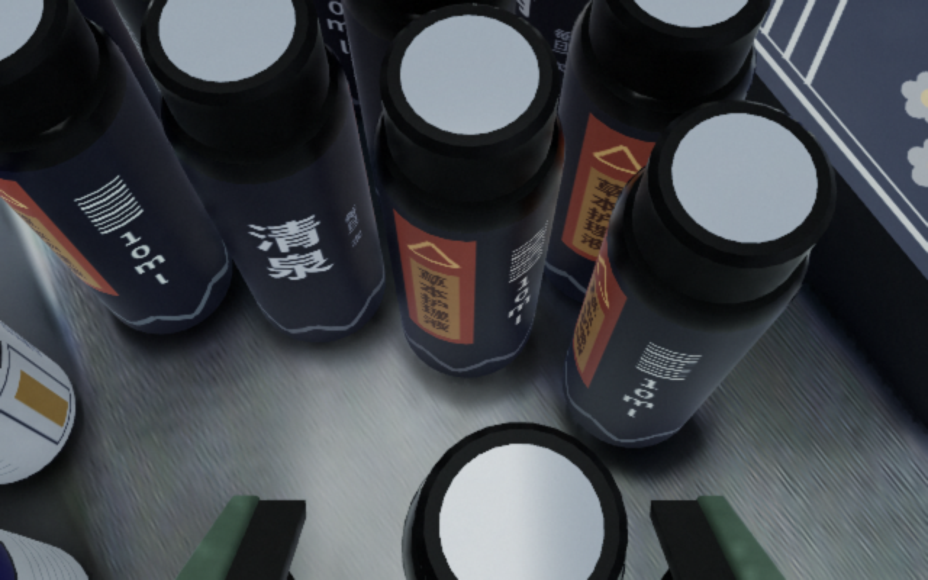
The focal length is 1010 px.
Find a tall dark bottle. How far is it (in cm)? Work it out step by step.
Location: (461, 312)
Opposite edges: (387, 242), (547, 246)
Size in the image = sqrt((547 - 387)**2 + (246 - 242)**2) = 160 px
True size ~ 3.1 cm
Distance = focal length * true size / size in the image = 1010 * 3.1 / 160 = 19.6 cm
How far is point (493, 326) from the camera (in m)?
0.216
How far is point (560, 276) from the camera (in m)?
0.249
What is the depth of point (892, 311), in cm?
23.3
